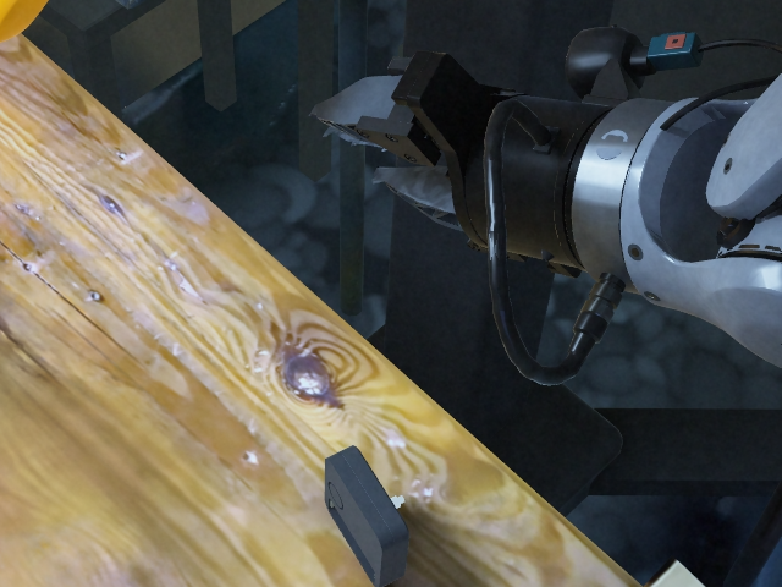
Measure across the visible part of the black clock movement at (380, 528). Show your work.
Actual size ≈ 6.9 cm
Edges: (335, 453), (405, 570)
Size in the image = sqrt((405 - 335)^2 + (570 - 453)^2) = 136 px
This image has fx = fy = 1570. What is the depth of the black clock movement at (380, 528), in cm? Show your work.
Depth = focal length * actual size / size in the image = 1570 * 6.9 / 136 = 79.7 cm
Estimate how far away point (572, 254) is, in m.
0.619
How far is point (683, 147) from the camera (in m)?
0.582
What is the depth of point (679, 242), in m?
0.590
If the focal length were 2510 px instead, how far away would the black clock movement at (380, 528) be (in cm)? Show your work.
Depth = focal length * actual size / size in the image = 2510 * 6.9 / 136 = 127.3 cm
